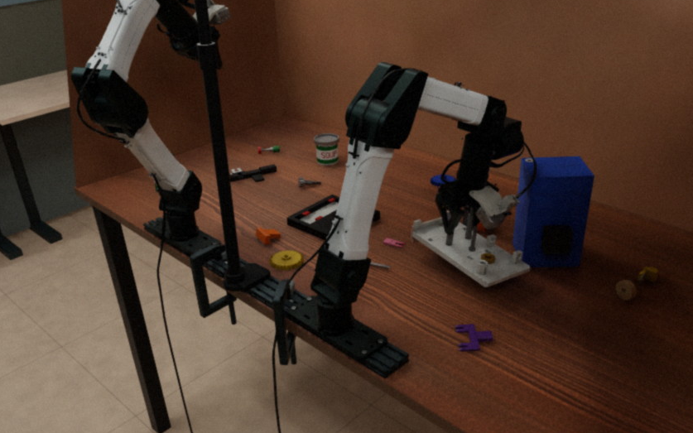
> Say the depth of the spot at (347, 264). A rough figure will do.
Close to 1.1 meters.
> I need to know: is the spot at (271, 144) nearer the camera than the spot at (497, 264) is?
No
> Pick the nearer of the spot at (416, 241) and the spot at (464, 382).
I'd say the spot at (464, 382).
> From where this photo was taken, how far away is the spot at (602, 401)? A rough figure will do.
Maybe 1.0 meters.
